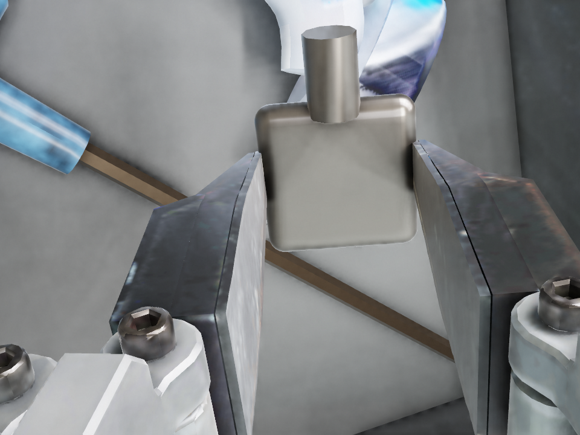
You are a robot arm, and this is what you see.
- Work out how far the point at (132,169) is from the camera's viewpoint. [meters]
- About 0.269 m.
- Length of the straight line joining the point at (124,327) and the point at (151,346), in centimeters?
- About 0.3 cm.
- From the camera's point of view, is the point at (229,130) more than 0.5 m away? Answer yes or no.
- No.
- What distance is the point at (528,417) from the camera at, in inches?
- About 2.7 in.
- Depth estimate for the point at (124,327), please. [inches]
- About 2.7 in.
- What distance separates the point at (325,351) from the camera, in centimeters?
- About 33.6 cm.
